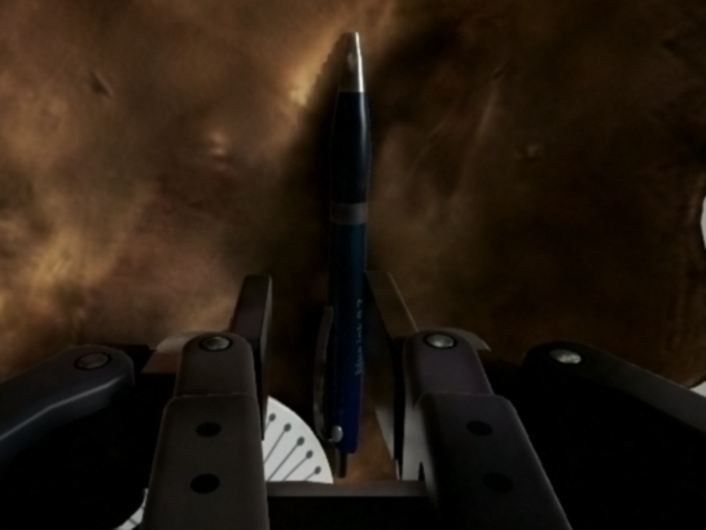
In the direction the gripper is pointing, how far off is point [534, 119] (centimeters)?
2.8 cm.
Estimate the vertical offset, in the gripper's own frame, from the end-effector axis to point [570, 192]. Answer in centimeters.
Up by 2.6 cm.
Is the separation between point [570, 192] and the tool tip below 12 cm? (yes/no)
Yes.
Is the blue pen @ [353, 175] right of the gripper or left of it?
Right.
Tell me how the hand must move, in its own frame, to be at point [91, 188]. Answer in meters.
Left by 0.055 m / up by 0.030 m / forward by 0.006 m.
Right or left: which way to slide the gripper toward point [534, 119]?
Right.
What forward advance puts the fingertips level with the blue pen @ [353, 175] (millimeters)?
22 mm.
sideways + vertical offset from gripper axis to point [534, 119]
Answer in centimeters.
Right by 6.1 cm / up by 4.5 cm.
